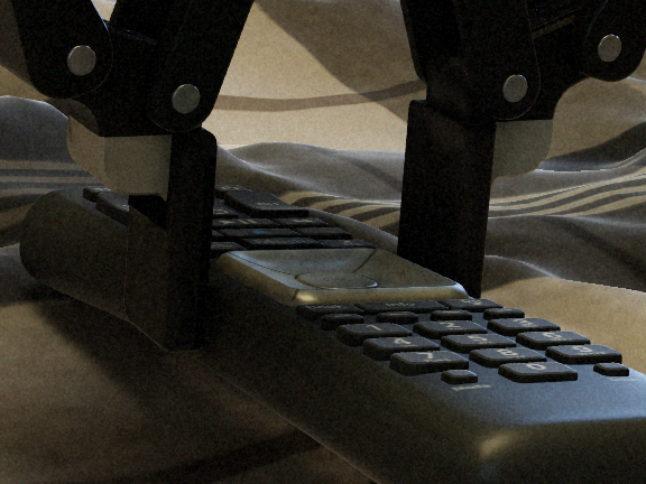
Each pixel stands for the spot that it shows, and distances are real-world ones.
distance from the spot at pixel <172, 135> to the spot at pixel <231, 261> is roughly 28 mm
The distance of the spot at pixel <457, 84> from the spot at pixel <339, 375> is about 79 mm.
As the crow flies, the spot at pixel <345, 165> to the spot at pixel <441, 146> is 230 mm.
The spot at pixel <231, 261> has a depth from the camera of 406 mm.
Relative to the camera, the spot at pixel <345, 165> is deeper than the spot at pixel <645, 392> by 307 mm.
